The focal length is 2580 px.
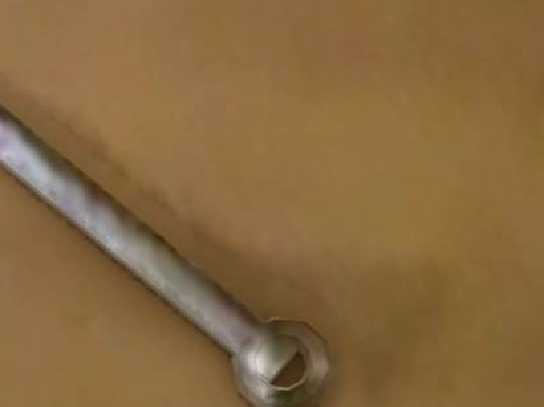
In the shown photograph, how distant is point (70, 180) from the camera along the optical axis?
1.487 ft

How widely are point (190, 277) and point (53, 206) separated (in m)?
0.028

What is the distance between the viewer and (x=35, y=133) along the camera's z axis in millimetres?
456

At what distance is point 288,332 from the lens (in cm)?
44.6

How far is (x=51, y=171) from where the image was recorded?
1.489 feet

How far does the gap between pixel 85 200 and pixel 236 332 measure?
3.6 cm

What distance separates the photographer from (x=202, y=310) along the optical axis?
447 millimetres

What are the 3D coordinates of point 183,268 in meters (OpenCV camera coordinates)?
(-0.015, 0.011, 0.449)

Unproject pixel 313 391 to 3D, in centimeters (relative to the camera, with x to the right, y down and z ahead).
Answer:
(0.7, 3.2, 44.3)

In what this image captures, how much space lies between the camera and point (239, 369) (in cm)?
44.4

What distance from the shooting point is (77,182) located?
17.85 inches

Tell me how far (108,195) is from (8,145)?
0.065 feet

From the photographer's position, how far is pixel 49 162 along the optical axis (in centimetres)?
45.4

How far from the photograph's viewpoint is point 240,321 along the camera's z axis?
0.447 m

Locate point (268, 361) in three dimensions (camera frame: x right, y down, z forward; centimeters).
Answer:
(-0.1, 2.7, 44.5)

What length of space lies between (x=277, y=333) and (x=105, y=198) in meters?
0.039
